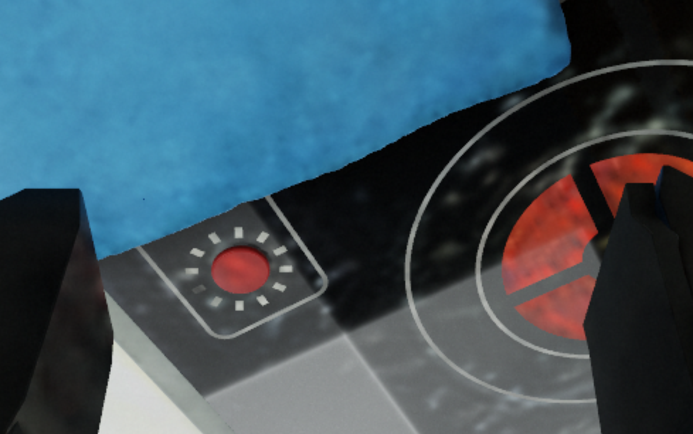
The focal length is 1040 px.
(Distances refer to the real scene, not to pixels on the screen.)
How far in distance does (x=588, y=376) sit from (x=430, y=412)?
1.48 inches

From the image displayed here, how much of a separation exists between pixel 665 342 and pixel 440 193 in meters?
0.12

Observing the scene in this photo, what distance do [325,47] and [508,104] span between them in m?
0.04

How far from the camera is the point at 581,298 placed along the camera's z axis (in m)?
0.23

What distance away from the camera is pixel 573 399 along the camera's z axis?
24.9 centimetres

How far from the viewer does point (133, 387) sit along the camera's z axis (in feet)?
0.78

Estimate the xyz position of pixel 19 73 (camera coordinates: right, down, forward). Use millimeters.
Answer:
(-55, -24, 174)

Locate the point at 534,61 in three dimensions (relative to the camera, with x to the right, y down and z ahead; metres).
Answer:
(0.033, -0.027, 0.184)

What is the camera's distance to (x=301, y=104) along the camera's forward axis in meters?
0.18

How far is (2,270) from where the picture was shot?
0.09 metres

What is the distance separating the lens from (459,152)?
0.20 metres

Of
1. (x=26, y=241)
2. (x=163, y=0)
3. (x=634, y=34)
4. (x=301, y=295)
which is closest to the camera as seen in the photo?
(x=26, y=241)

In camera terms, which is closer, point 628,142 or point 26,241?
point 26,241

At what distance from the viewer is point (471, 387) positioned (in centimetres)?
24.3

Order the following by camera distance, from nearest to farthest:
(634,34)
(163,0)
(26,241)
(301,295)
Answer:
(26,241) < (163,0) < (634,34) < (301,295)

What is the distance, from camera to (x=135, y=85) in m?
0.18

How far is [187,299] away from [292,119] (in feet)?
0.17

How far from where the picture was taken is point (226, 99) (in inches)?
7.19

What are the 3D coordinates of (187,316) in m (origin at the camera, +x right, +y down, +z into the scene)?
(-0.034, 0.021, 0.221)

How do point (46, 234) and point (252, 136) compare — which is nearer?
point (46, 234)

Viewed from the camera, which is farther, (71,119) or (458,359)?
(458,359)

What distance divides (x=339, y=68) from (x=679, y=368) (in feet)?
0.35

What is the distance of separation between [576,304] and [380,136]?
69 millimetres
